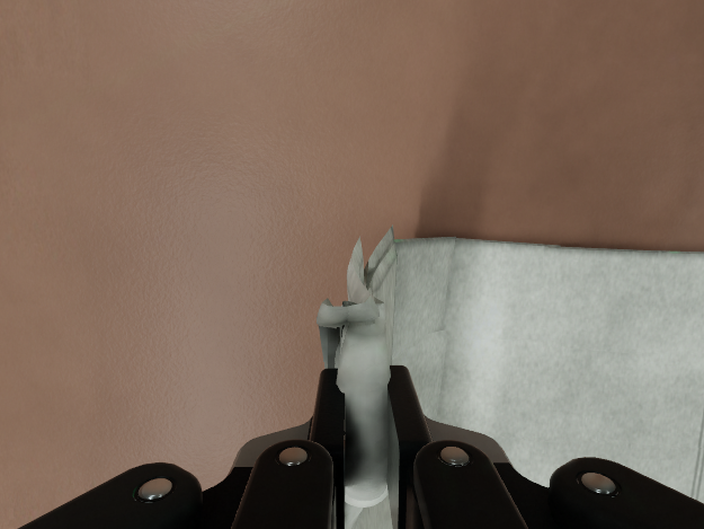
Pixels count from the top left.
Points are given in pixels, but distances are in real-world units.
From the spot at (136, 115) to the spot at (242, 25) it is 9.4 cm.
The spot at (78, 450) is at a depth of 33.8 cm.
The depth at the spot at (136, 115) is 29.7 cm.
